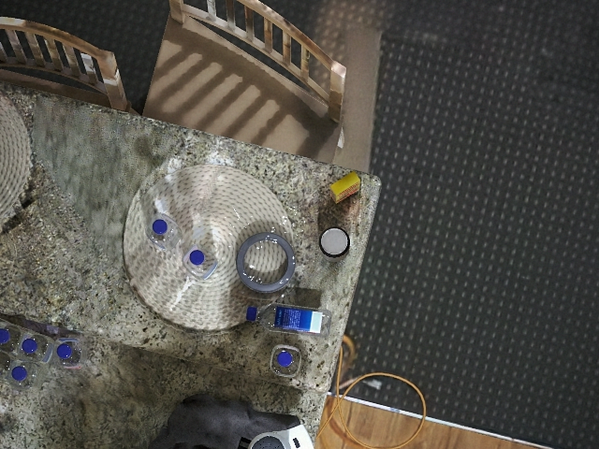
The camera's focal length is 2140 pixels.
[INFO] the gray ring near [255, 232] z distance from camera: 4.6 m.
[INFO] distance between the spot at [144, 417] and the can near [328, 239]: 0.6 m.
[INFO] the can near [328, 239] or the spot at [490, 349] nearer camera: The can near [328, 239].
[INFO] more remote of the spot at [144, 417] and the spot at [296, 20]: The spot at [296, 20].
